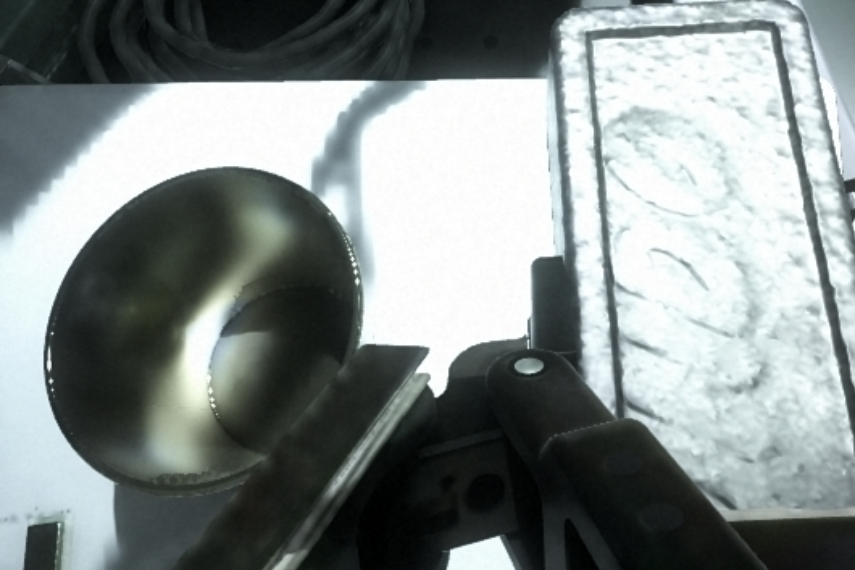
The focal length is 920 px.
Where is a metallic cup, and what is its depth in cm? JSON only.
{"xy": [234, 320], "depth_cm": 26.0}
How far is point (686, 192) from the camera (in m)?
0.16
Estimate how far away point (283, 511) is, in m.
0.09
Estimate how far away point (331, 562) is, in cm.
9.6
